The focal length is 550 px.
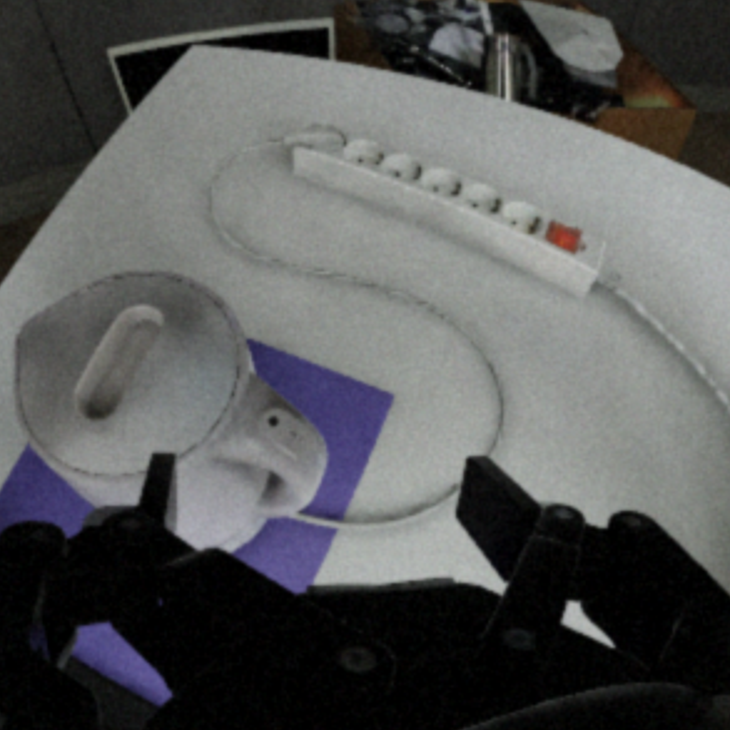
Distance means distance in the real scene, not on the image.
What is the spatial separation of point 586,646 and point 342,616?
0.145ft

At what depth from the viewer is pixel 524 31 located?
1.250 m

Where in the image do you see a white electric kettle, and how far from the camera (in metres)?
(227, 432), 0.238 metres

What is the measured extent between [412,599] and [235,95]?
0.678 meters

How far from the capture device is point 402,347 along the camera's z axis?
0.472m

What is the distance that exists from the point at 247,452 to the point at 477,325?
303 mm

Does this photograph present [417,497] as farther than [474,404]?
No

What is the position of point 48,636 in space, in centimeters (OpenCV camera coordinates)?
(-6.2, 5.7, 9.0)

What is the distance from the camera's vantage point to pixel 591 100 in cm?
137.8

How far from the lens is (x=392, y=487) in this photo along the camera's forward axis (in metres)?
0.414

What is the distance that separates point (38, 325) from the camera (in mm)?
250

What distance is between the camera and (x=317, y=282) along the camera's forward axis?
496 mm

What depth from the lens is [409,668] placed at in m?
0.076

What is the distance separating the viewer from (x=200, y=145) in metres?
0.579

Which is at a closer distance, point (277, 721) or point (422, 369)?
point (277, 721)

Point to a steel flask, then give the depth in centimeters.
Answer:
(499, 85), 107.5 centimeters

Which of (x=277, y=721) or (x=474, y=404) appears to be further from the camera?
(x=474, y=404)

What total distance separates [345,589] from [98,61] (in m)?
1.448

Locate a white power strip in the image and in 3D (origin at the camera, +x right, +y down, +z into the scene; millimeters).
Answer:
(467, 215), at (100, -138, 504)

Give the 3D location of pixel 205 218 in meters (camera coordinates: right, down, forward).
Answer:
(-0.156, -0.150, 0.525)
